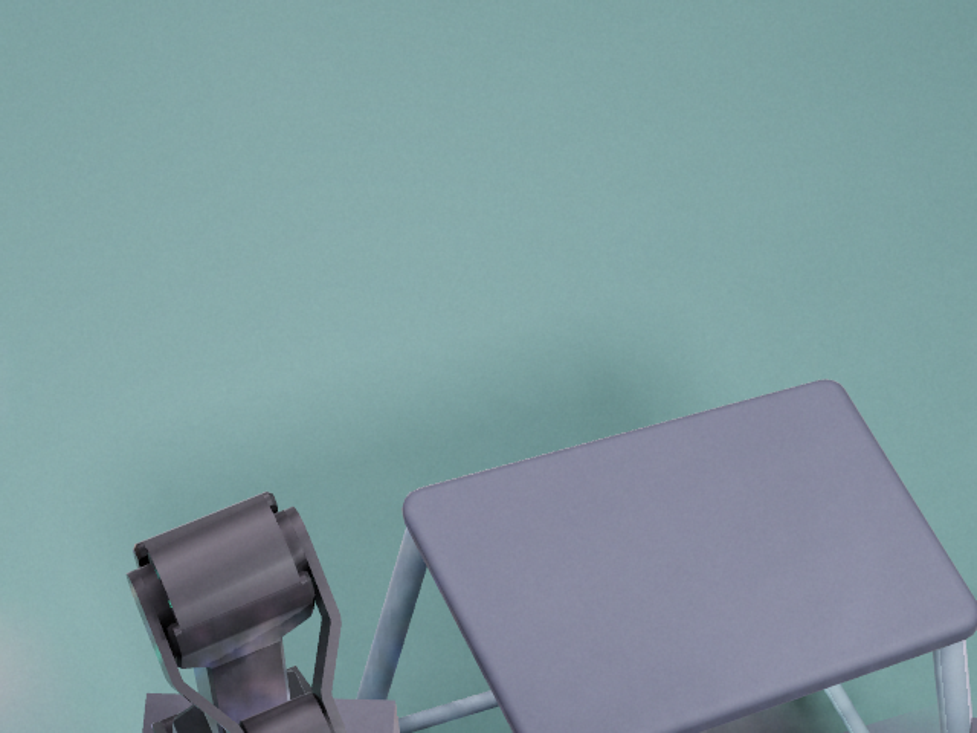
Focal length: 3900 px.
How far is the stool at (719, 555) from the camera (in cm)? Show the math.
Physical size ~ 34.2 cm
Endpoints: (396, 555), (949, 555)
Size in pixels = 949 - 396 = 553 px
Depth = focal length * physical size / size in pixels = 3900 * 34.2 / 553 = 241.2 cm
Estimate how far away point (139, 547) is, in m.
1.77
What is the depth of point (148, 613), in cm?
176.4
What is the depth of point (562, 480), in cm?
238.8
